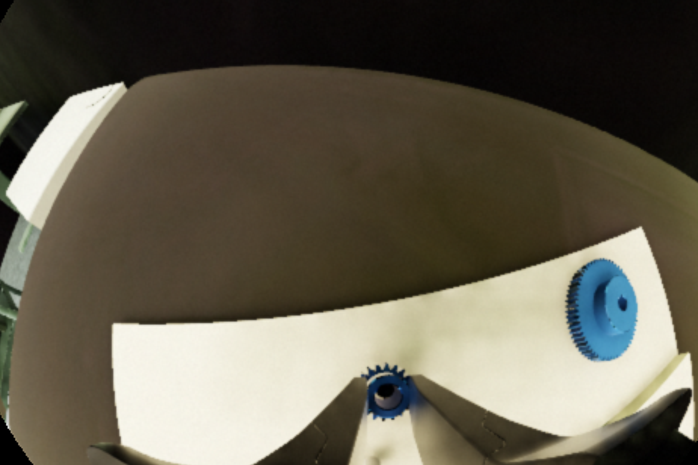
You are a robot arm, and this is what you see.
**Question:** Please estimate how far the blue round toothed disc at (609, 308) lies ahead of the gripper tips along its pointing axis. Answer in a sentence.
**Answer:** It's 1.7 cm.

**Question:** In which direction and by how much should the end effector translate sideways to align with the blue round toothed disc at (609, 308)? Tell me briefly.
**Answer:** Close to 12.5 cm right.

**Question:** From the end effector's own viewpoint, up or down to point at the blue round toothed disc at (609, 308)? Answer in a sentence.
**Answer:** Shift up.

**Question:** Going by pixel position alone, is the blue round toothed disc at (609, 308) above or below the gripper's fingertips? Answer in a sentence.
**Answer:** In the shot, the blue round toothed disc at (609, 308) is above the gripper's fingertips.

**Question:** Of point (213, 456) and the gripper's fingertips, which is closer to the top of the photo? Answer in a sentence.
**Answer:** The gripper's fingertips are nearer the top of the photo than point (213, 456).

